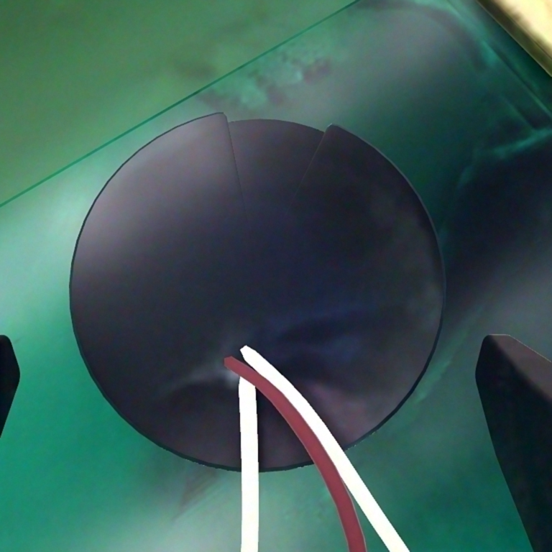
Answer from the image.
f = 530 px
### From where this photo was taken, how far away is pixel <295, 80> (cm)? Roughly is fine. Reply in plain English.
The z-distance from the camera to pixel <295, 80> is 23cm.

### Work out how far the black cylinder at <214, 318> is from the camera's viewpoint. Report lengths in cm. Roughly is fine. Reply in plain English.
Measured from the camera, the black cylinder at <214, 318> is 10cm away.

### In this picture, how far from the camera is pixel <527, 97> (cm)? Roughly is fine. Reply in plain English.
The range from the camera to pixel <527, 97> is 23cm.

